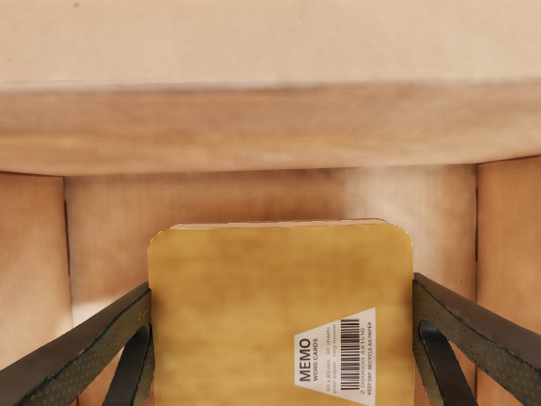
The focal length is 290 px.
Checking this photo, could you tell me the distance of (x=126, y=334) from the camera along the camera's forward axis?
7.4 cm

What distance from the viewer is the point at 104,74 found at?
3.0cm

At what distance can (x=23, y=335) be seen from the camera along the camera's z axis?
0.105m

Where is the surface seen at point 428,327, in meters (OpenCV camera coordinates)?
(0.046, 0.036, 0.085)

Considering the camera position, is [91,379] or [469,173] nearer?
[91,379]

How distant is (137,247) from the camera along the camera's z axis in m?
0.129

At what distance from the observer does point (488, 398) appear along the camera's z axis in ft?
0.415

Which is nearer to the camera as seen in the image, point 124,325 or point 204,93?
point 204,93

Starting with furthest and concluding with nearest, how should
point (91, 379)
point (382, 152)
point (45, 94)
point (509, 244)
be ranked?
point (509, 244) > point (382, 152) > point (91, 379) > point (45, 94)

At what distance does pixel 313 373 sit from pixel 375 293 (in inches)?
1.22

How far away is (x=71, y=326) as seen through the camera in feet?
0.427

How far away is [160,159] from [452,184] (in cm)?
12.1

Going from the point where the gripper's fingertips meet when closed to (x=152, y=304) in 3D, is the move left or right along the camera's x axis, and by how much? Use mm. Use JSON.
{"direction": "left", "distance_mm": 39}

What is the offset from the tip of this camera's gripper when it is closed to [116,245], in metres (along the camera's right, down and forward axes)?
(-0.071, -0.011, 0.030)

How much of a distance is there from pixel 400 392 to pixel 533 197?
3.16 inches

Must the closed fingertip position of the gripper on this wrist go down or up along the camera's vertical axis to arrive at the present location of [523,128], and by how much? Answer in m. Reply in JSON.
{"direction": "up", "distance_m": 0.043}

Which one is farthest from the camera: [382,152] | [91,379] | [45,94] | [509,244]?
[509,244]

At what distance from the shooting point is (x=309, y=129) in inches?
1.96

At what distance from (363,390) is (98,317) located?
79mm

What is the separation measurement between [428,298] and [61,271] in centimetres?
13.9

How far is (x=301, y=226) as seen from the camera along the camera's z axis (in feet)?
0.292

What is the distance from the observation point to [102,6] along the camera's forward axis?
0.032 metres

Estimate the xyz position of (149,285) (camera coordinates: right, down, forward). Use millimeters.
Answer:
(-36, 25, 89)

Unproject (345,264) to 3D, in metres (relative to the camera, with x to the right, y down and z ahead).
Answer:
(0.023, 0.019, 0.089)

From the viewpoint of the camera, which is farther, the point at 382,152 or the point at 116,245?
the point at 116,245

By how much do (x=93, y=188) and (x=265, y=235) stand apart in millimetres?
86

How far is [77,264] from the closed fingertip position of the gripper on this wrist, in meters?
0.094
